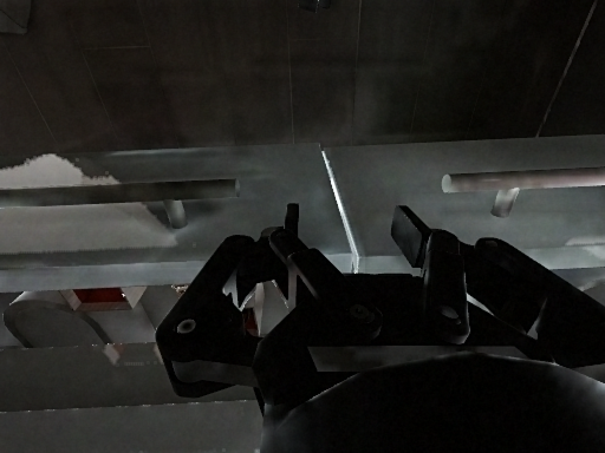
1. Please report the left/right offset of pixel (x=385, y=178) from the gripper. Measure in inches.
Right: 2.1 inches.
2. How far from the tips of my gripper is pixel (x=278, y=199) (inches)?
Approx. 2.5 inches.
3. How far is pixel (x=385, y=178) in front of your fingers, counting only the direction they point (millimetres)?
Approx. 90 millimetres.
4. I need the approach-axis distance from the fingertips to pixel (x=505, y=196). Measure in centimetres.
Approx. 1.1 centimetres.
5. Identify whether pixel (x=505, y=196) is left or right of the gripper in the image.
Right.
